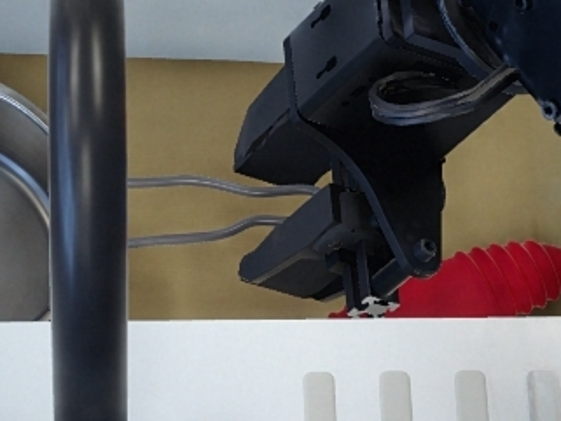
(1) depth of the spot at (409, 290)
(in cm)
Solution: The depth is 96.0 cm.
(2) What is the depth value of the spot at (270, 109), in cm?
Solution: I'd say 94.9 cm.
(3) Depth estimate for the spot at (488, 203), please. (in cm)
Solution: It's roughly 99.5 cm from the lens.
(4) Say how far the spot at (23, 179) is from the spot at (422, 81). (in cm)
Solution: About 15.1 cm apart.
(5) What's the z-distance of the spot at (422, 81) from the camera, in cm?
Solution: It's about 87.8 cm away.
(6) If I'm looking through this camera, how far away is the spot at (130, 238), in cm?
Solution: About 94.5 cm.
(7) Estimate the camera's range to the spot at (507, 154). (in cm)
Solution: It's about 100.4 cm away.
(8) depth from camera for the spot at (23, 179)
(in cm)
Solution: It's 98.2 cm away.
